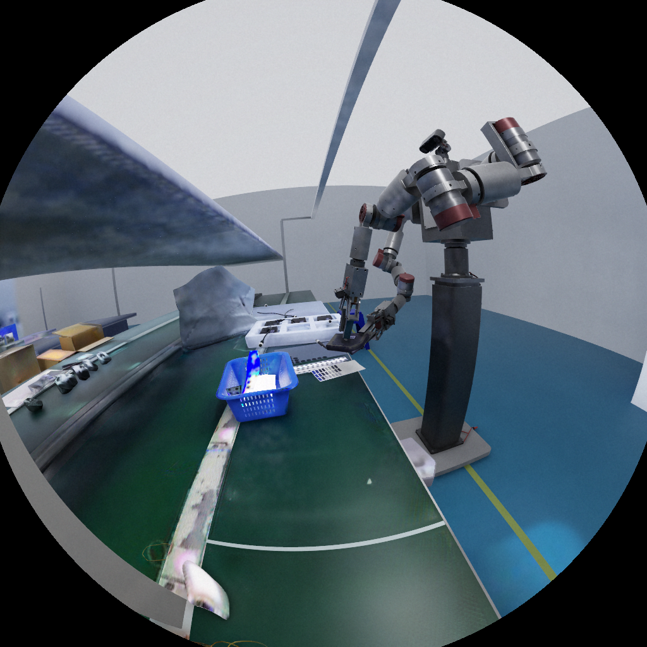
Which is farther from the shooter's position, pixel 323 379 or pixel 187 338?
pixel 187 338

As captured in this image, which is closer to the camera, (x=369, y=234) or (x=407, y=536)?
(x=407, y=536)

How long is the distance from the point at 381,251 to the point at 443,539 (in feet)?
3.826

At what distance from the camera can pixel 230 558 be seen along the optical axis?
0.592 ft

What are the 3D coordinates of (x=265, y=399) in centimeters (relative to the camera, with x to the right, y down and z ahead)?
(-12.7, 16.8, 49.4)

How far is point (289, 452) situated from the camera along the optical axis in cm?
40.3

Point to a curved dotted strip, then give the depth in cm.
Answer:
[253, 364], 67.9 cm

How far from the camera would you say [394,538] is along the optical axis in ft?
0.683

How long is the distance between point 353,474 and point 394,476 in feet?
0.225

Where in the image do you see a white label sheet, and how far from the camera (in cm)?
(326,373), 73.8 cm

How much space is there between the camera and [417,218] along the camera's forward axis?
95.1 cm

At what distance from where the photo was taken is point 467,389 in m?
0.857

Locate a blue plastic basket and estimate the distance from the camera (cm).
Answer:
(270, 408), 50.8 cm

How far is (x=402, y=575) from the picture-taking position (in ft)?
0.496

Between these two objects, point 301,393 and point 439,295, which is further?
point 439,295

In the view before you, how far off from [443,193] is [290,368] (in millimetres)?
507

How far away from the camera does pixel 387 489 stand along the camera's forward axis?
295 mm

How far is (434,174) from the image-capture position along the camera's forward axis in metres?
0.325

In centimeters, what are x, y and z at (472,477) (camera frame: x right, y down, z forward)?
(65.2, 67.4, 74.1)

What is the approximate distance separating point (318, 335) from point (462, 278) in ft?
2.096
